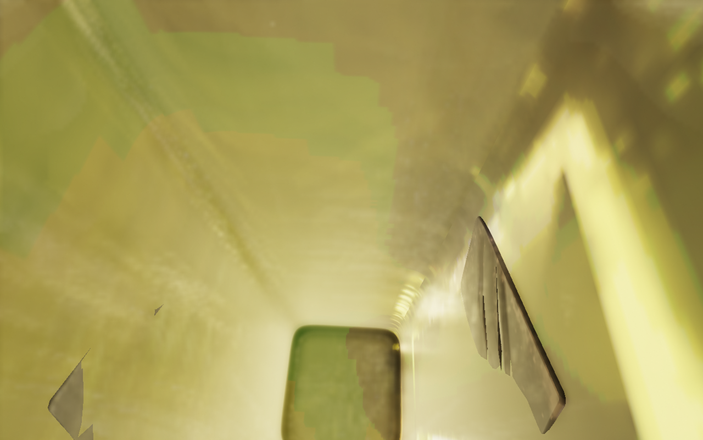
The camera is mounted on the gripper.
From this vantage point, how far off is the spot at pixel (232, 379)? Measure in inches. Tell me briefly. The spot at pixel (232, 379) sits 4.0in from the camera.
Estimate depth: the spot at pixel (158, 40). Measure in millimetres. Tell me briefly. From the viewpoint of this photo, the spot at pixel (158, 40) is 47mm away.
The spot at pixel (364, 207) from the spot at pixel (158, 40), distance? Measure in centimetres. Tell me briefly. The distance separating the spot at pixel (364, 207) and the spot at pixel (158, 40) is roughly 5.0cm.
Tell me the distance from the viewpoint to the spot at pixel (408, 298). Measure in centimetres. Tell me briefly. The spot at pixel (408, 298) lies at roughly 13.9cm from the camera.
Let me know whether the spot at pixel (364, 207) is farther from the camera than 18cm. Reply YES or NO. NO
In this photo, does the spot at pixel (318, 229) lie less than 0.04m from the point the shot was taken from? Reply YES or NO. NO
